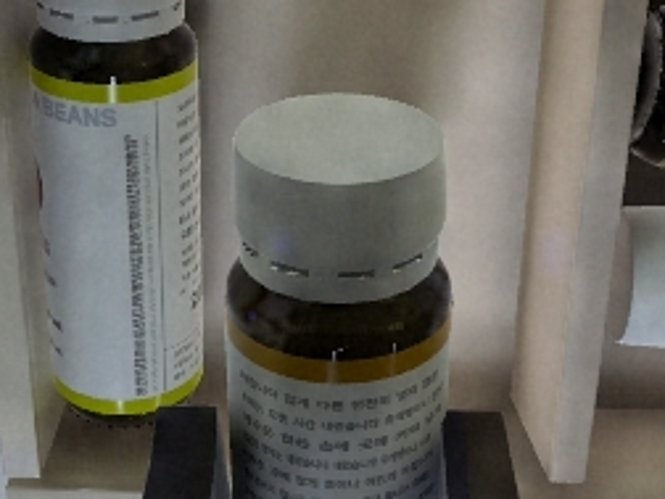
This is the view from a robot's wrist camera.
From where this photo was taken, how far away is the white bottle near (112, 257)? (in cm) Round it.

approximately 20cm

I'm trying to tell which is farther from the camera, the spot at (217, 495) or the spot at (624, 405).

the spot at (624, 405)

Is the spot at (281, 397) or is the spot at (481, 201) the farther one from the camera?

the spot at (481, 201)

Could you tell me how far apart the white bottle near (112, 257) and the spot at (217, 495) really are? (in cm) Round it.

approximately 7cm

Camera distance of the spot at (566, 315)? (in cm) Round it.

approximately 20cm

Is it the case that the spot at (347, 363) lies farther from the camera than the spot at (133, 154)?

no

